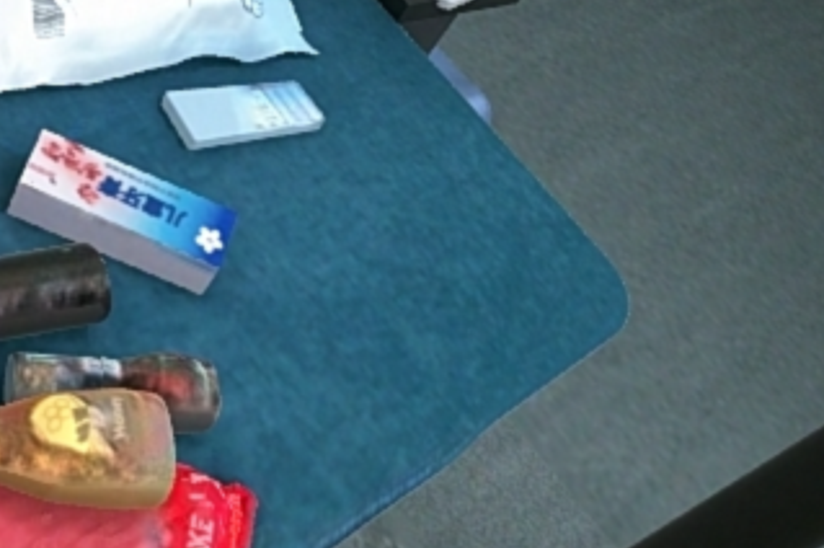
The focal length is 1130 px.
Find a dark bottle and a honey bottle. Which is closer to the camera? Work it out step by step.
Dark bottle: pixel (32, 295), depth ≈ 71.1 cm
Honey bottle: pixel (42, 440), depth ≈ 63.6 cm
Compare the depths: 63.6 < 71.1
Answer: honey bottle
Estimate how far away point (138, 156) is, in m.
0.89
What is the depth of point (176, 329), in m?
0.80
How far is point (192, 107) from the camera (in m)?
0.92
